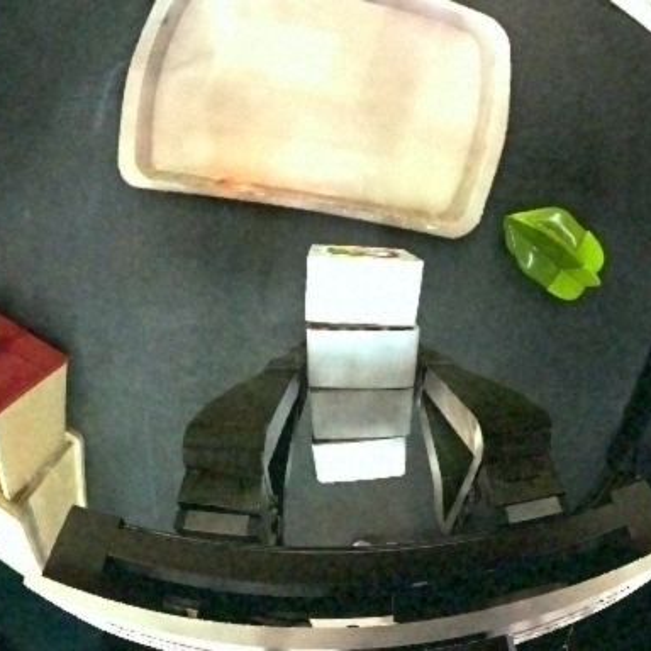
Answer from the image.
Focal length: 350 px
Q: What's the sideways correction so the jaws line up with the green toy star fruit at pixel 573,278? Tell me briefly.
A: Maybe 0.138 m to the right.
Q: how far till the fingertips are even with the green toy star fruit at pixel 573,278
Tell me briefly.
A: 0.043 m or so.
